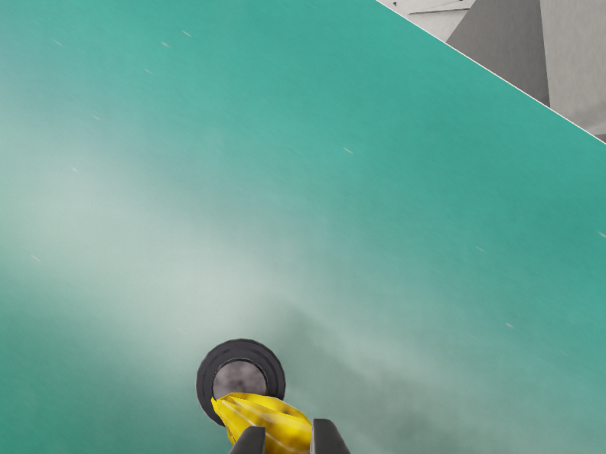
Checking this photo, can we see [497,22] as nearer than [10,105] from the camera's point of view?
No

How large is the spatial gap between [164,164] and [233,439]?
72 mm

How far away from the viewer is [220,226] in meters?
0.16

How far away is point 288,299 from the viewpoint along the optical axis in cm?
15.9

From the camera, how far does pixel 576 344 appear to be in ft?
0.52

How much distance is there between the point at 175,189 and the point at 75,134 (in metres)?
0.03

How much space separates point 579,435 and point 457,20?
0.57 meters

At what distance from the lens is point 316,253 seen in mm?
160

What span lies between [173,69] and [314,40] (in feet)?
0.12

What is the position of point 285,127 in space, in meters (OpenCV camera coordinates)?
(-0.004, -0.024, 0.161)

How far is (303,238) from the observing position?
16.0 centimetres

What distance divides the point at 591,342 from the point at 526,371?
0.02 m

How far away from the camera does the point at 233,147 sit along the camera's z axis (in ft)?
0.53

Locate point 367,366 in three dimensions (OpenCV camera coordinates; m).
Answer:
(0.015, 0.033, 0.159)

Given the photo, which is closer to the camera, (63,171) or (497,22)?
(63,171)

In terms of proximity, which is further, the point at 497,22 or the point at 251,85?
the point at 497,22

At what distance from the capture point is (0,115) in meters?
0.16

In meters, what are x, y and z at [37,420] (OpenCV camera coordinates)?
(-0.063, 0.046, 0.158)

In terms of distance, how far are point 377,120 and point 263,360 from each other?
70 millimetres

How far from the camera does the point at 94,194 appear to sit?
0.524 feet

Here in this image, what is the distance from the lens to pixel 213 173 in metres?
0.16
